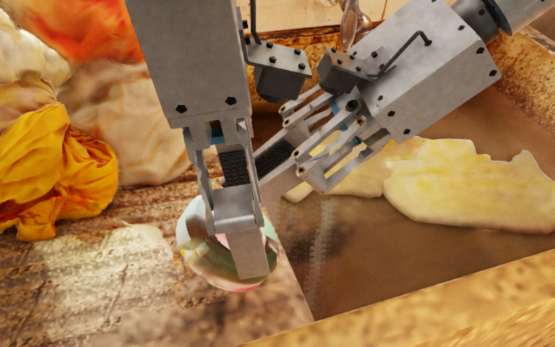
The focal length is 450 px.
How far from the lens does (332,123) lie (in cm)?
33.6

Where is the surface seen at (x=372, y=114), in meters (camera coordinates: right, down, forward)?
(0.064, -0.040, 0.308)

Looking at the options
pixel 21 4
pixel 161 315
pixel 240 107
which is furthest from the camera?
pixel 21 4

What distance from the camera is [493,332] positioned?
405mm

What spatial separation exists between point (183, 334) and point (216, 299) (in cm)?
4.4

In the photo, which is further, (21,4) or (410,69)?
(21,4)

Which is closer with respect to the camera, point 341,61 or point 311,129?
point 341,61

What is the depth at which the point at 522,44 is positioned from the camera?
78.2cm

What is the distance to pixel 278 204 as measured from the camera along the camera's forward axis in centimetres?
59.4

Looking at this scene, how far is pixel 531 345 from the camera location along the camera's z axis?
1.615 ft

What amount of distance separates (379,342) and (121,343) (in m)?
0.21

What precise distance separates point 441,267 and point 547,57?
440 mm

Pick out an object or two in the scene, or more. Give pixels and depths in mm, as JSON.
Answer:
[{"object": "mustard cloth", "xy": [50, 168], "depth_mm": 409}, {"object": "yellow cloth", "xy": [471, 189], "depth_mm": 620}, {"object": "metal tap lever", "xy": [347, 20], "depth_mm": 601}]

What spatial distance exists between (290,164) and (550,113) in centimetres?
59.4

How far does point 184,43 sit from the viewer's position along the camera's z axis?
187 mm

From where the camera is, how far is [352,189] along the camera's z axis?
61.3 centimetres

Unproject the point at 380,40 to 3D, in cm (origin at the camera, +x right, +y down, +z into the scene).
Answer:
(7.7, -10.0, 34.0)

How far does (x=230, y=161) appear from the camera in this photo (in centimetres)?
31.5
